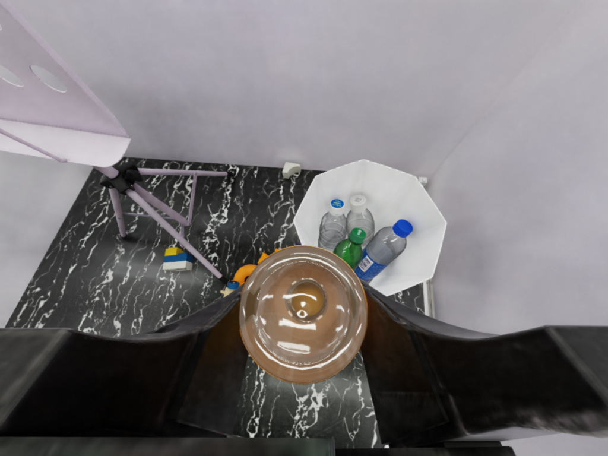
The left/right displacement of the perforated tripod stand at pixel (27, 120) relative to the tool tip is 30.2 centimeters to the left.
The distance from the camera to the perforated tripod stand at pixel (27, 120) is 23.6 centimeters.
